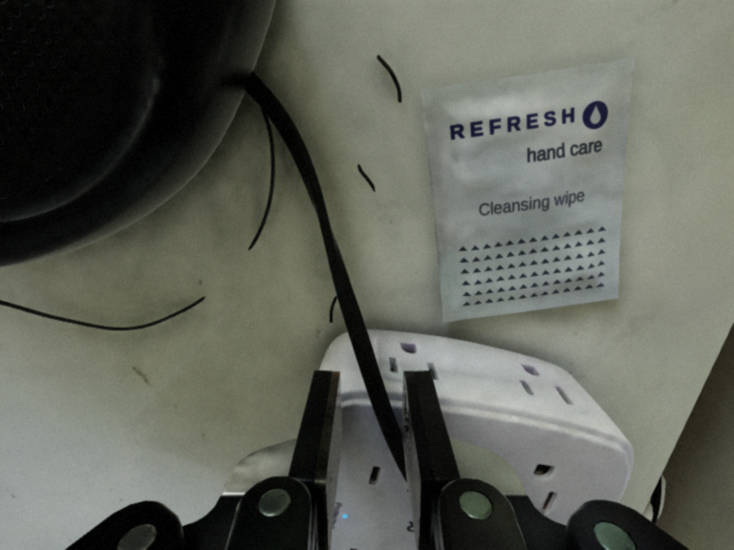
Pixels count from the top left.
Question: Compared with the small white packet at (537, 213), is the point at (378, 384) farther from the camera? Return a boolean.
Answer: False

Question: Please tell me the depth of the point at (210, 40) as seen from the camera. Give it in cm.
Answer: 8.2 centimeters

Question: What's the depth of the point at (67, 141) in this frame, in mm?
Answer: 81 millimeters

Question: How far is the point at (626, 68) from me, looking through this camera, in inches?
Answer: 4.7 inches

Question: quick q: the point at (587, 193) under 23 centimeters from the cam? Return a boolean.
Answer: True

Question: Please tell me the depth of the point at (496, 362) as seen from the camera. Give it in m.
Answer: 0.139 meters

